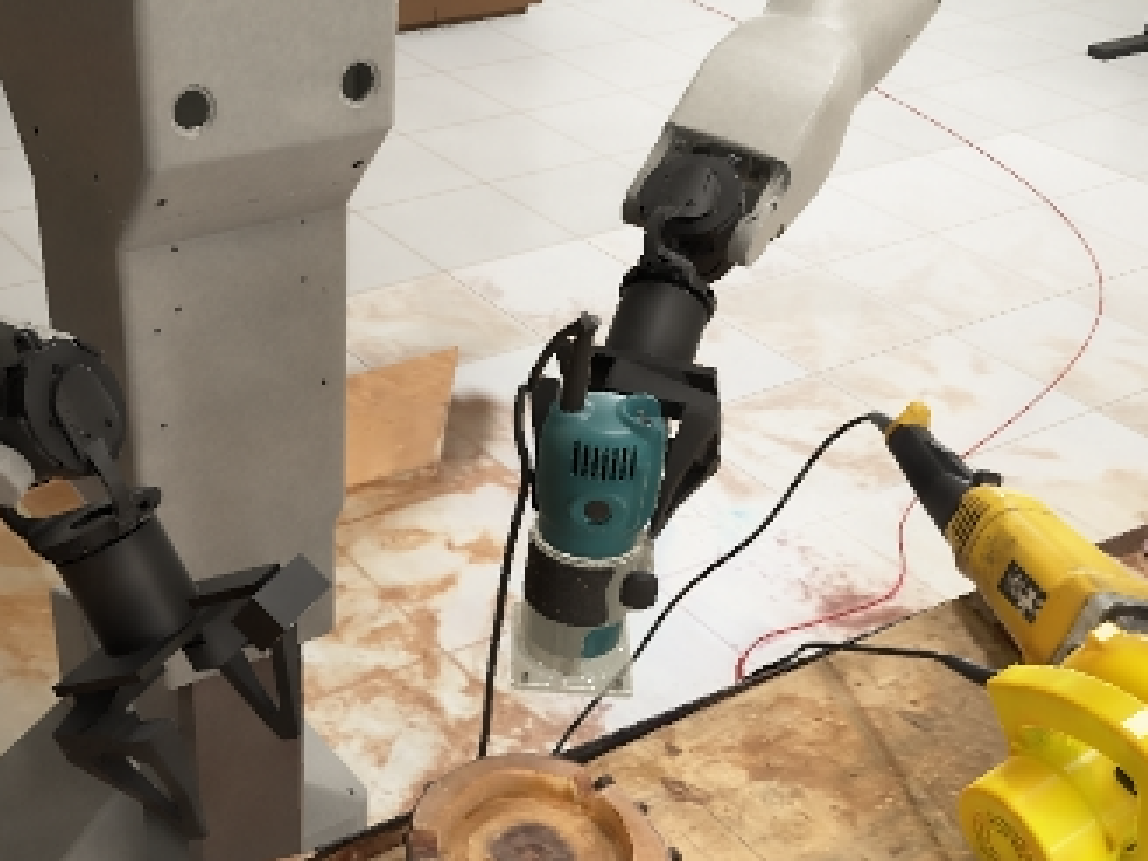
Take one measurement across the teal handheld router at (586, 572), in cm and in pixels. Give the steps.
Physical span ≈ 19.2 cm
Edges: (577, 695), (600, 392)
Span in pixels = √((600 − 577)² + (695 − 392)²) = 304 px
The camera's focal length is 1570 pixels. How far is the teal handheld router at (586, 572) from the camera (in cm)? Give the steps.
Depth = focal length × physical span ÷ span in pixels = 1570 × 19.2 ÷ 304 = 99.2 cm
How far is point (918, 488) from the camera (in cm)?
129.2
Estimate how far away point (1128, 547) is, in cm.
135.0
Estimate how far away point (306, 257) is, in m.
1.149
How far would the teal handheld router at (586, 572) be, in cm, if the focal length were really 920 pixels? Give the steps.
Depth = focal length × physical span ÷ span in pixels = 920 × 19.2 ÷ 304 = 58.1 cm
